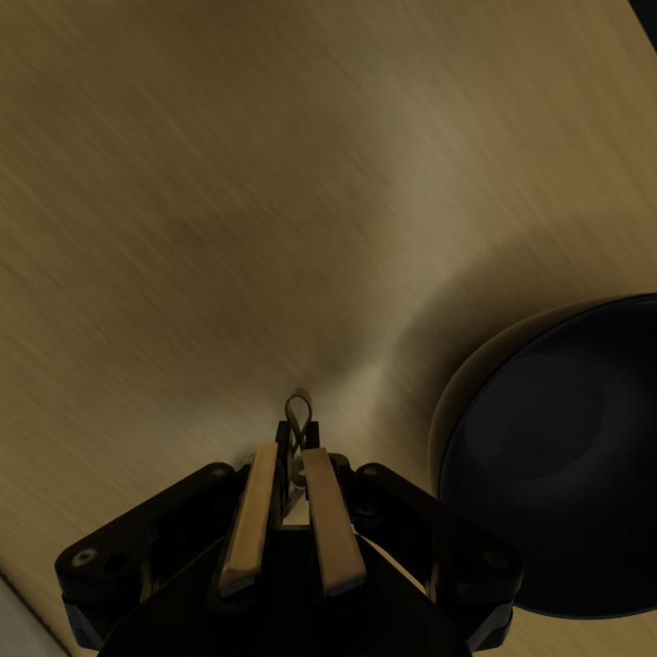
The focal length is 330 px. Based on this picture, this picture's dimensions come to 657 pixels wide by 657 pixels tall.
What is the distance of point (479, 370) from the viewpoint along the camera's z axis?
0.495 feet

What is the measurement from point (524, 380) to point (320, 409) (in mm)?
130

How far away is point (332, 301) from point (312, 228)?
0.04 meters

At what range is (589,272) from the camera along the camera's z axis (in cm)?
20.5

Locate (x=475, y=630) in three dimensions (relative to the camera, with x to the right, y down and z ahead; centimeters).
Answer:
(3.6, 7.5, 7.4)

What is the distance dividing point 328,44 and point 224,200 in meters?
0.09

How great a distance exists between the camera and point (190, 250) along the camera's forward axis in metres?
0.19

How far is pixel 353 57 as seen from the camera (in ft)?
0.60

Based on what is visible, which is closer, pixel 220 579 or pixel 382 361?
pixel 220 579

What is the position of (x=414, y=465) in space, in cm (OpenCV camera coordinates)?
(5.9, 9.8, 22.0)

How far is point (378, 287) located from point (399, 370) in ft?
0.18

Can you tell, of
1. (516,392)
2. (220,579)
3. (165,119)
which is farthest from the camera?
(516,392)

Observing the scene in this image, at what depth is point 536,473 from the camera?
22.0 cm

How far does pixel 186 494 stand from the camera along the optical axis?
10.5 cm

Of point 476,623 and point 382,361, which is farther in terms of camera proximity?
point 382,361

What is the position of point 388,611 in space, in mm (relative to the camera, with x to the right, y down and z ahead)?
(14, 69, 71)

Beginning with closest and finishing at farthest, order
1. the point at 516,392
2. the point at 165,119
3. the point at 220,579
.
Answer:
the point at 220,579 < the point at 165,119 < the point at 516,392

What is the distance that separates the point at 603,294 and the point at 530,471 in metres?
0.12

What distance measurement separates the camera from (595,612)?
16.4 cm

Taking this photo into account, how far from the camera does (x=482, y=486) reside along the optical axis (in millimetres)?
216

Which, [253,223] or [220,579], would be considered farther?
[253,223]

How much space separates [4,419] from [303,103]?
27.3 cm

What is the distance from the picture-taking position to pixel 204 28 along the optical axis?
0.18 metres
